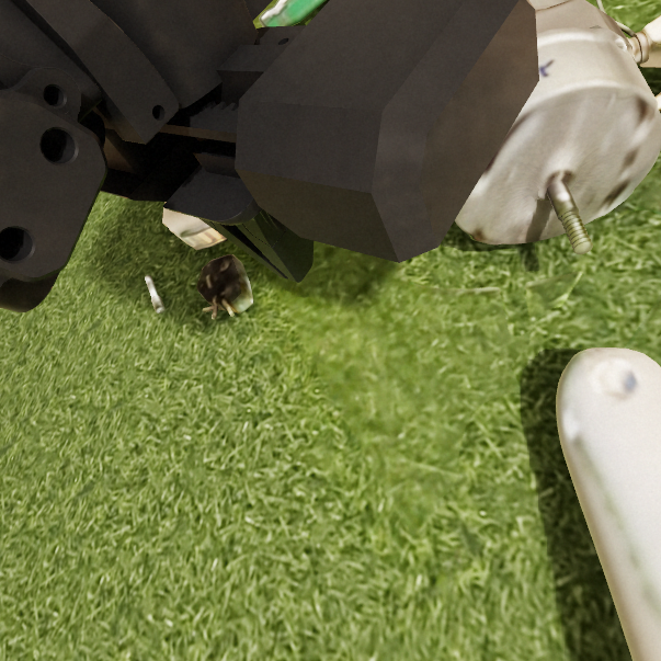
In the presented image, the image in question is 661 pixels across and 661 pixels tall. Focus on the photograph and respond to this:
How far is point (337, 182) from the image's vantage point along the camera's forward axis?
9.0 cm

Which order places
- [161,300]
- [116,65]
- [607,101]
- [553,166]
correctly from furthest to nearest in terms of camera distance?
[161,300], [553,166], [607,101], [116,65]

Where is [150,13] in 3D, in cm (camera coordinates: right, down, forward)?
(-3.8, -6.7, 11.1)

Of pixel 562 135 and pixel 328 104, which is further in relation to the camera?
pixel 562 135

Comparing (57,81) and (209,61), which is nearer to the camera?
(57,81)

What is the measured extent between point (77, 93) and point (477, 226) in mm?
162

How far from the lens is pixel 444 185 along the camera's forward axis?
94mm

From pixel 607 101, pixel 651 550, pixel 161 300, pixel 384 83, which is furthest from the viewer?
pixel 161 300

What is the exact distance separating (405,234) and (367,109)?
0.023 meters

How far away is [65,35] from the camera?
98 millimetres

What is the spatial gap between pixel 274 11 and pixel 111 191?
285 mm

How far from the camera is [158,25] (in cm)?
11.3

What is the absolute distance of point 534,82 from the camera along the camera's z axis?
112 mm

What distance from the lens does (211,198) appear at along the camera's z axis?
0.142 meters

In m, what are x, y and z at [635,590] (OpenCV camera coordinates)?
(0.079, 0.067, 0.135)

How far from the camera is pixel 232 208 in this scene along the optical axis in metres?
0.136

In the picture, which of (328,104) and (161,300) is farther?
(161,300)

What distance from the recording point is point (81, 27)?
10.0 centimetres

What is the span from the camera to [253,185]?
4.19 inches

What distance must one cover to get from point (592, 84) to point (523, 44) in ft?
0.266

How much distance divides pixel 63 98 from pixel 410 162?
65 mm

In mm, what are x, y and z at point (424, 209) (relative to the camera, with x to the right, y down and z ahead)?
(17, -21, 91)

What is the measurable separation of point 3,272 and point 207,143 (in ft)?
0.236
